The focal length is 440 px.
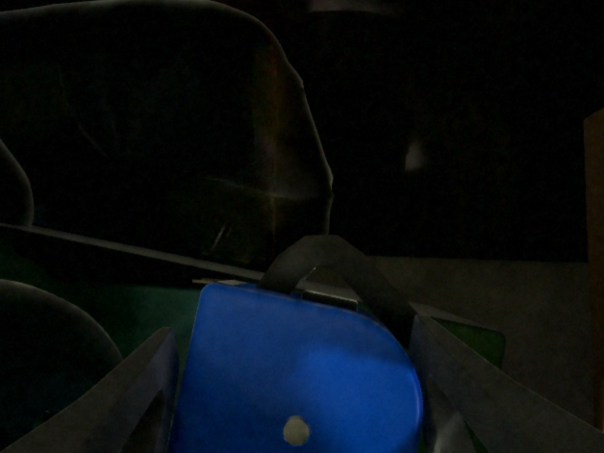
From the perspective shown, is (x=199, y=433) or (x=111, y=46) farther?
(x=111, y=46)

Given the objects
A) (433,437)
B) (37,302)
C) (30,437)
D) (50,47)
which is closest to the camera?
(30,437)

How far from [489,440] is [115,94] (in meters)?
0.257

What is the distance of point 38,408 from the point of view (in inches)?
4.83

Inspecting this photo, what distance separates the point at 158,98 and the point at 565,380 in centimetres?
35.6

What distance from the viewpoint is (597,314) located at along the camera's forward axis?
0.333 metres

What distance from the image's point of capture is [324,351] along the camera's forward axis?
0.104 metres

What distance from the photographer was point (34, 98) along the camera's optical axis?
261 mm

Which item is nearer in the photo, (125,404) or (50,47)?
(125,404)

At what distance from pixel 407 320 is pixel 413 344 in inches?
0.42

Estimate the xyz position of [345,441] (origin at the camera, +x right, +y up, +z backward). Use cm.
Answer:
(1.0, -4.9, -10.1)

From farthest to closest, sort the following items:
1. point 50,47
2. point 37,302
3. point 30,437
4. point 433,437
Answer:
1. point 50,47
2. point 37,302
3. point 433,437
4. point 30,437

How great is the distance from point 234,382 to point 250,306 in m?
0.018

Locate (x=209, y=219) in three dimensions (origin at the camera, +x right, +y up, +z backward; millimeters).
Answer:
(-63, 5, -299)

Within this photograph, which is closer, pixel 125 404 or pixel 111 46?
pixel 125 404

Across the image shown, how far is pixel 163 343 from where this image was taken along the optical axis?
0.102 metres

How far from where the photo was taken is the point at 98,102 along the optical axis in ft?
0.851

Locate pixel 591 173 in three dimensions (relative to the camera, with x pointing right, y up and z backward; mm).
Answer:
(226, 41, -345)

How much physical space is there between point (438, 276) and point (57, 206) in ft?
0.946

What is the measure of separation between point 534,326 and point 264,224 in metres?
0.227

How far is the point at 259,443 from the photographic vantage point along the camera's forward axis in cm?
10.3

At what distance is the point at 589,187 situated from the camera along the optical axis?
0.349 metres

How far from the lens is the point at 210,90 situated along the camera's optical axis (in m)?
0.250
